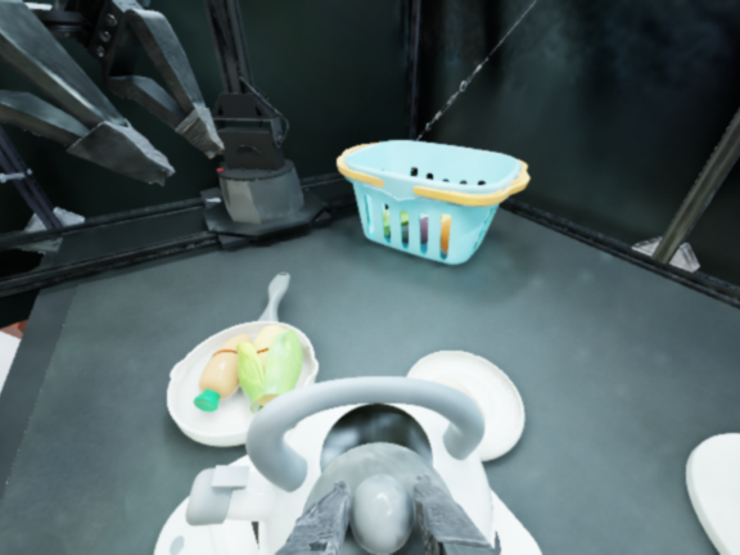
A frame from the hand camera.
- How far is the light blue basket at 393,190 from me, looking through this camera?
- ~41 centimetres
- Compute the depth of the spot at 720,249 in camera coordinates.
- ~38 centimetres
- In this picture, how far from the camera is the spot at 186,475?
- ~24 centimetres
- Is the spot at 72,328 located more distant from the camera compared to the spot at 153,154? True or false?
- true
- From the light blue basket at 393,190, how far is the spot at 456,301?
- ~16 centimetres
- Give the 3D distance separating the spot at 266,114 and the spot at 407,57.
- ~44 centimetres
- Would you say the spot at 266,114 is behind the spot at 407,57, depth-wise, from the camera's view? True or false?
- false
